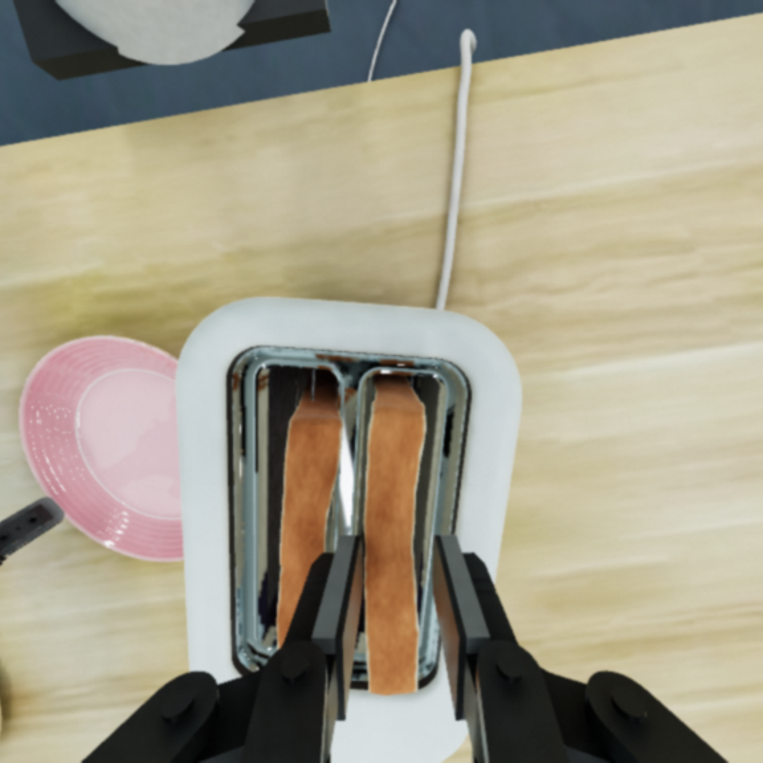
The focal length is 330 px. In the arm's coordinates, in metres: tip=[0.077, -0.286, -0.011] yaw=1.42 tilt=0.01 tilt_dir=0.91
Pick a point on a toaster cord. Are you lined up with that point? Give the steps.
Toaster cord: pixel (468, 48)
Going straight down, the gripper lands at: (398, 565)
Error right in the picture: about 0.052 m
Error up in the picture: about 0.260 m
Picture right, in the arm's axes = (cos(yaw), sin(yaw)) = (cos(1.42), sin(1.42)) = (0.150, 0.989)
Picture up, in the arm's axes = (-sin(yaw), cos(yaw)) = (-0.989, 0.150)
Move = error right * picture right + error up * picture up = 0.052 * (0.150, 0.989) + 0.260 * (-0.989, 0.150) = (-0.249, 0.090) m
New position = tip + move = (0.077, -0.286) + (-0.249, 0.090) = (-0.172, -0.196) m
Length of the move = sqrt((-0.249)^2 + 0.090^2) = 0.265 m
Lined up (within 0.02 m)? 0.265 >= 0.02, so no
